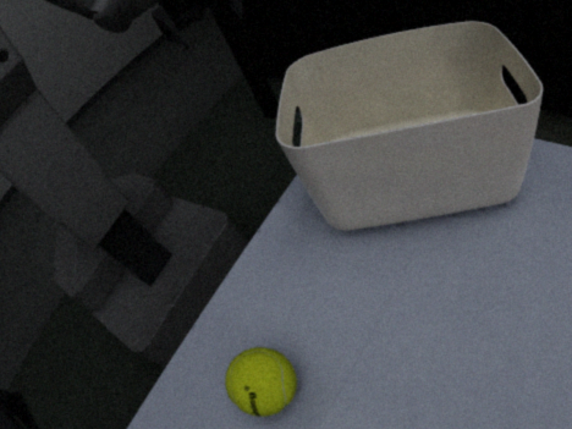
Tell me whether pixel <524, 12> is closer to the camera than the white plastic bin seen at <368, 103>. Nope.
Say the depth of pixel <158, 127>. In this image, the depth of pixel <158, 127> is roughly 2.25 m.
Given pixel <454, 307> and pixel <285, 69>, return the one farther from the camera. Of pixel <454, 307> and pixel <285, 69>, the camera is farther from pixel <285, 69>.
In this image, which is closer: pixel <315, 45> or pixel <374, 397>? Of the two, pixel <315, 45> and pixel <374, 397>, the one nearest the camera is pixel <374, 397>.
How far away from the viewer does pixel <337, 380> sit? The distance between the camera and pixel <337, 380> comes out to 0.33 m.
